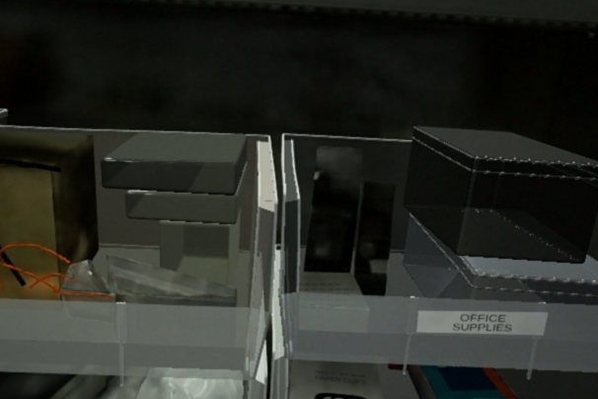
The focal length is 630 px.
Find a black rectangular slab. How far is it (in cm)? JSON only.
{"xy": [343, 196], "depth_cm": 55.5}
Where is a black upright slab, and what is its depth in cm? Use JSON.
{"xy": [369, 240], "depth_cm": 56.4}
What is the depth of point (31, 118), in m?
0.691
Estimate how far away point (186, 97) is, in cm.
67.5
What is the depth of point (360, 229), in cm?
57.1
